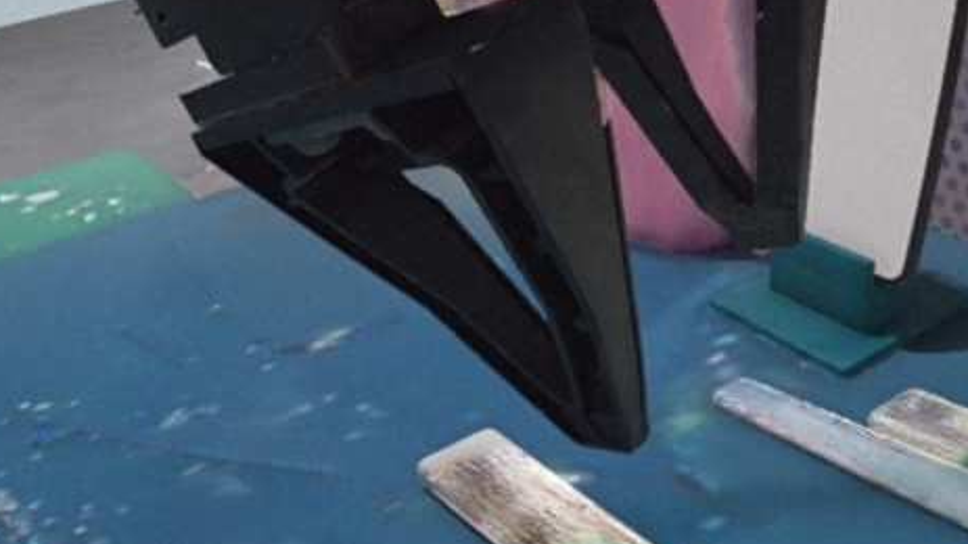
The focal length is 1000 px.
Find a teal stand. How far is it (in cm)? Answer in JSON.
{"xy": [793, 310], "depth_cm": 37.4}
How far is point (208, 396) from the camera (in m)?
0.350
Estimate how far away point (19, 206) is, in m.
0.545
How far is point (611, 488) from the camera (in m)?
0.291
